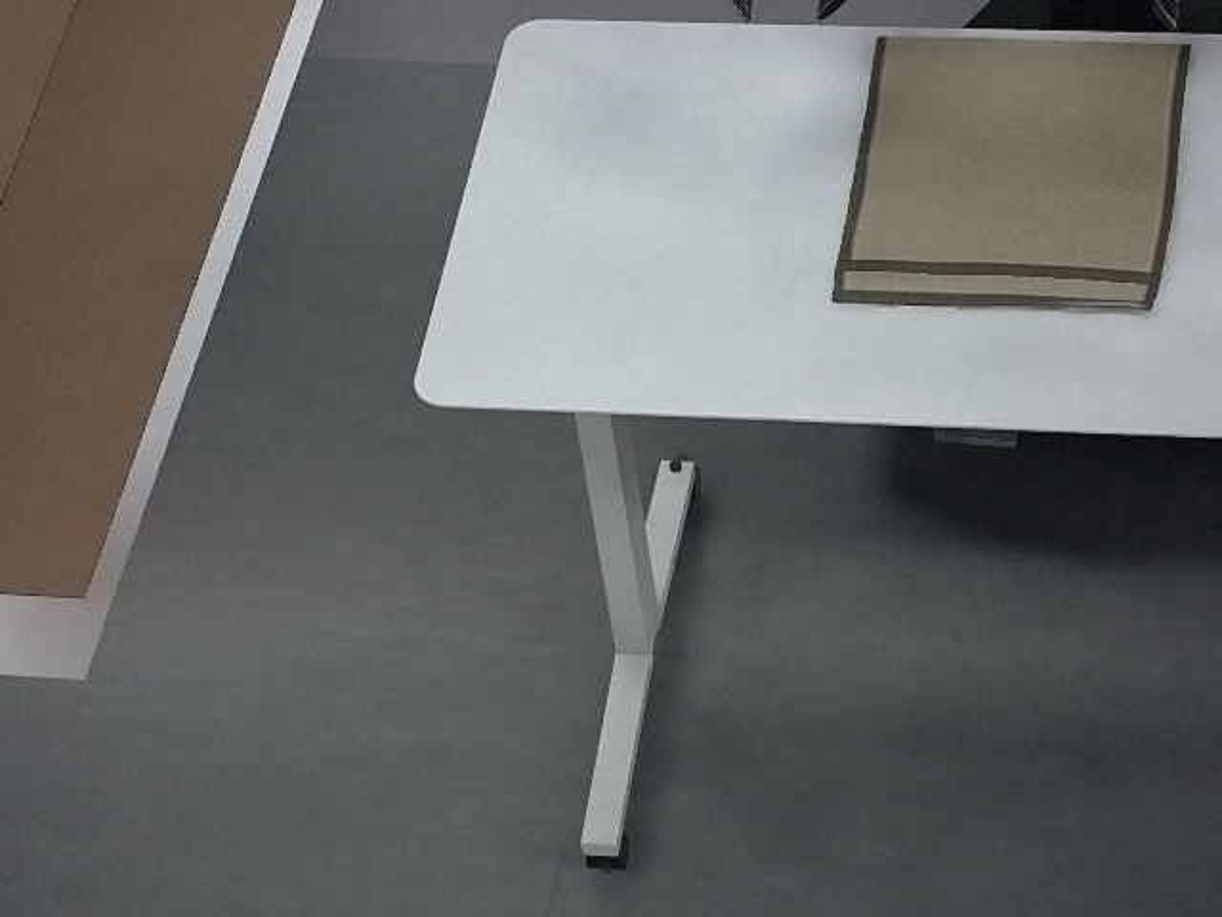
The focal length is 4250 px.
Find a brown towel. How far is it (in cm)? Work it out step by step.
Location: (936, 180)
Edges: (855, 169), (1175, 180)
Apparent size = sqrt((1175 - 855)^2 + (180 - 169)^2) = 320 px
Actual size: about 33.6 cm
Distance = focal length * actual size / apparent size = 4250 * 33.6 / 320 = 446.2 cm
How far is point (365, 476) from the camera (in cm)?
535.6
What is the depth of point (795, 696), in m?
5.039
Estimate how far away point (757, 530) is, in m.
5.223
